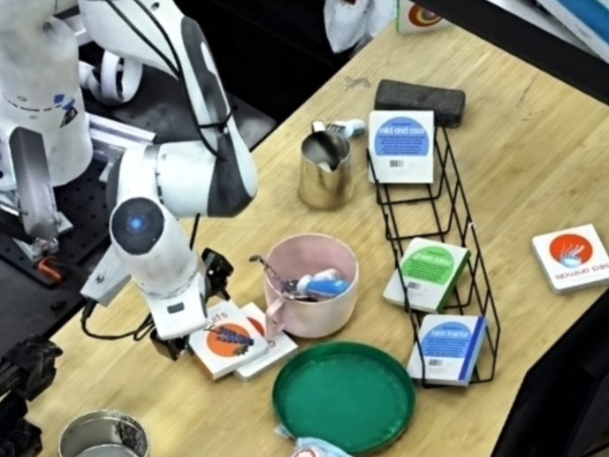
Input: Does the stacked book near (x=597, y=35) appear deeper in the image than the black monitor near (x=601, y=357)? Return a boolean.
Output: True
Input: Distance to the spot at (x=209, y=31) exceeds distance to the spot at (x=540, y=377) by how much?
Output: About 2.08 m further away.
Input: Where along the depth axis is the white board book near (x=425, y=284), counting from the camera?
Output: Looks like 4.37 m.
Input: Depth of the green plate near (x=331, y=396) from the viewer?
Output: About 4.28 m from the camera.
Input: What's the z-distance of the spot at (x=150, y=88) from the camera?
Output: 4.73 m or so.
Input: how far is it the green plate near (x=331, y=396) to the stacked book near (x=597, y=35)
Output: I'd say 0.77 m.
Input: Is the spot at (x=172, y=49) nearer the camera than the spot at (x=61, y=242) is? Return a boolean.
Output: True
